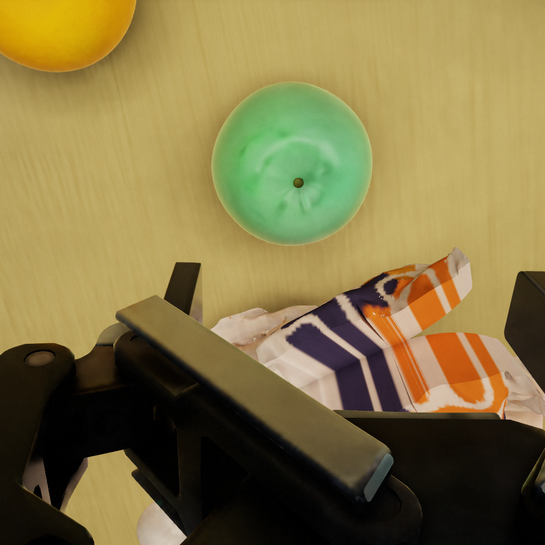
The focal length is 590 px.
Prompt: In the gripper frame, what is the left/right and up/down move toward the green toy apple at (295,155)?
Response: Move 1.1 centimeters to the left and 1.3 centimeters up.

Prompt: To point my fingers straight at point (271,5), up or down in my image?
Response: Move up in the image.

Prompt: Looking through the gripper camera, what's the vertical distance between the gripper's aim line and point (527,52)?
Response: Just 4.8 centimeters up.

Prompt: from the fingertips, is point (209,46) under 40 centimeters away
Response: Yes

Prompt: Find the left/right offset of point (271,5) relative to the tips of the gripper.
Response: I'd say 1.9 centimeters to the left.

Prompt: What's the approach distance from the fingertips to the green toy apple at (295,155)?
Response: 9.4 centimeters in the pointing direction.

